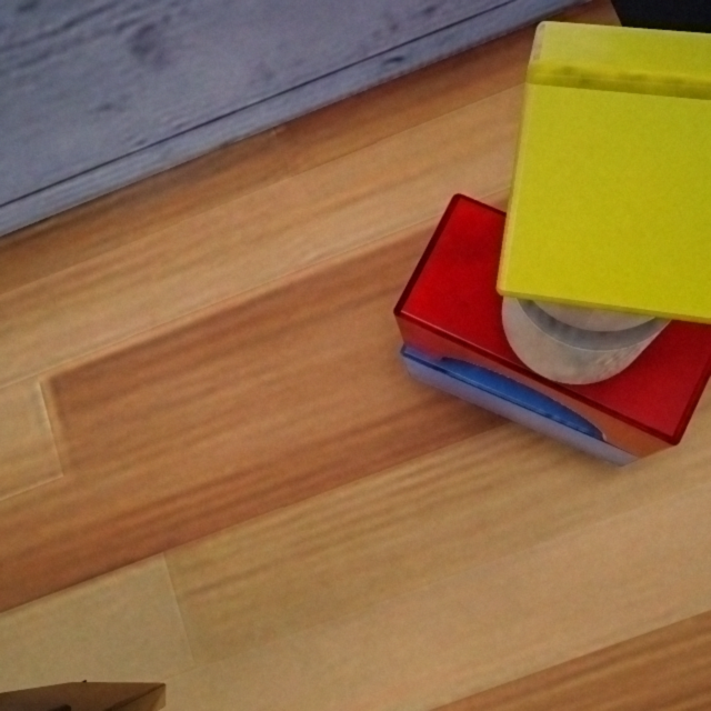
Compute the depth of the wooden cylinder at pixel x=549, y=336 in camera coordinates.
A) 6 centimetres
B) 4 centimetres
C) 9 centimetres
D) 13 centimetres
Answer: D)
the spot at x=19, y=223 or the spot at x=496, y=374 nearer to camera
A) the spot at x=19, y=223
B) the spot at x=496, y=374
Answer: B)
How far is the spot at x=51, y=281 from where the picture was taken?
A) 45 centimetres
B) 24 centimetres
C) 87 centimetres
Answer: B)
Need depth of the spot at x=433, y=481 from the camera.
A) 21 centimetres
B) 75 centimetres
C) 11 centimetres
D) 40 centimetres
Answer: A)
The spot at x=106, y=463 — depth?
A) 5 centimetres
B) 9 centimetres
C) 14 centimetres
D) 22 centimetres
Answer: D)
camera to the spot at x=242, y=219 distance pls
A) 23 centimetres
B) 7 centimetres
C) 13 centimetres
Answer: A)
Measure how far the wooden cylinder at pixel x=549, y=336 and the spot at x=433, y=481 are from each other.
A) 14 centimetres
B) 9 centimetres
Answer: B)
